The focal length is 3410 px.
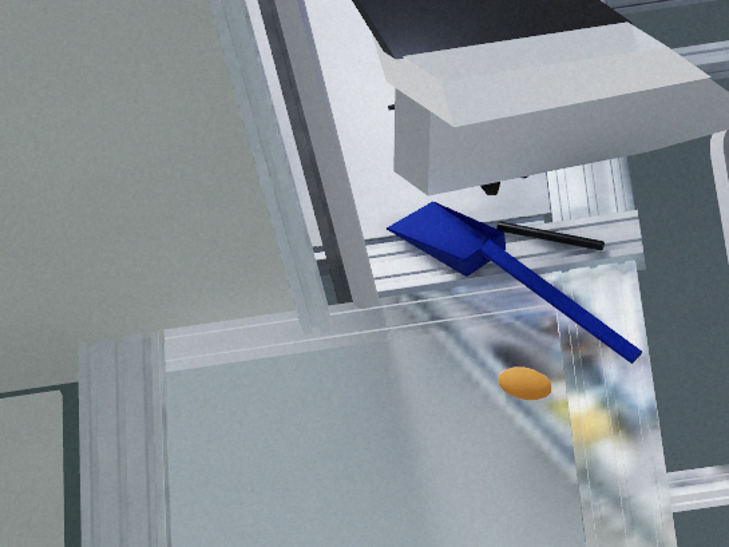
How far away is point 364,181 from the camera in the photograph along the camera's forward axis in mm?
3731

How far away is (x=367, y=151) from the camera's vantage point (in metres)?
3.755

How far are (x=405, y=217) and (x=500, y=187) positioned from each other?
111 millimetres

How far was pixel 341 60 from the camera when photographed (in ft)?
12.604

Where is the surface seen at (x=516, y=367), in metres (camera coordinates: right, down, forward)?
(0.158, 0.097, 3.523)

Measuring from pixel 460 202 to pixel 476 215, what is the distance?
0.027m

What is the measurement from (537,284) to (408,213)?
0.192 m

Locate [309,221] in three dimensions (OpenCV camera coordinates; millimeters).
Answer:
(-60, -57, 3708)

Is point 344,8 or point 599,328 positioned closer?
point 599,328

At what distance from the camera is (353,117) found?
12.430ft

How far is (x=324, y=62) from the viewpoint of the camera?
12.613ft

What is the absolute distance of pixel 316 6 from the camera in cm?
389.8

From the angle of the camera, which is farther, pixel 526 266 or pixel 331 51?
pixel 331 51

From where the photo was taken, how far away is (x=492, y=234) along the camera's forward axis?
3638 mm

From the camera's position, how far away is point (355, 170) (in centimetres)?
374.2

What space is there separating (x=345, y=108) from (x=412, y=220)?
0.634 ft
